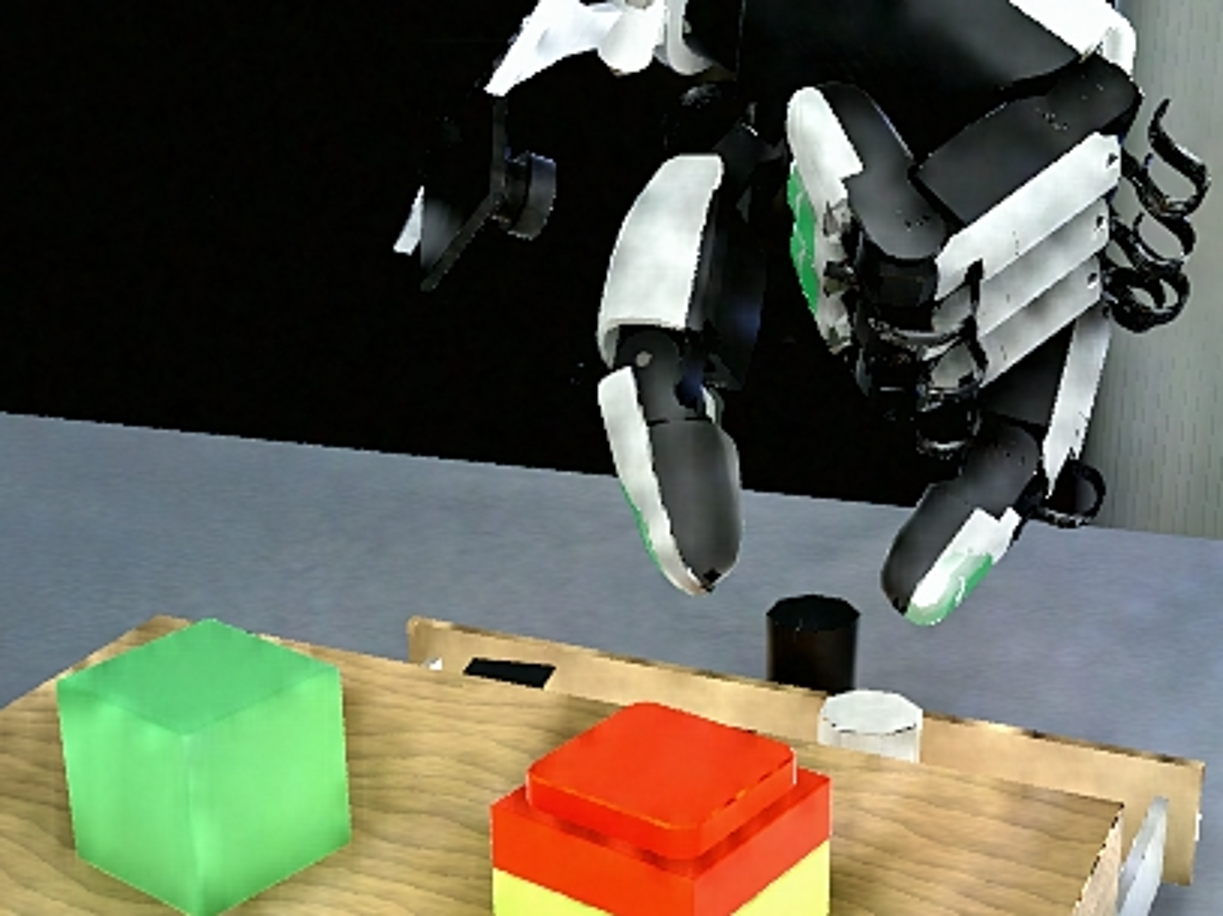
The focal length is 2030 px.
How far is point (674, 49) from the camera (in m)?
0.491
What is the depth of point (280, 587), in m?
0.578
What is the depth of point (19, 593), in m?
0.575
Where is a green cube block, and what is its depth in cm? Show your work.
Location: (262, 779)
Edge pixels: (69, 787), (345, 752)
Apparent size = sqrt((345 - 69)**2 + (787 - 752)**2) = 278 px
Real size ~ 4.0 cm
Distance = focal length * real size / apparent size = 2030 * 4.0 / 278 = 29.2 cm
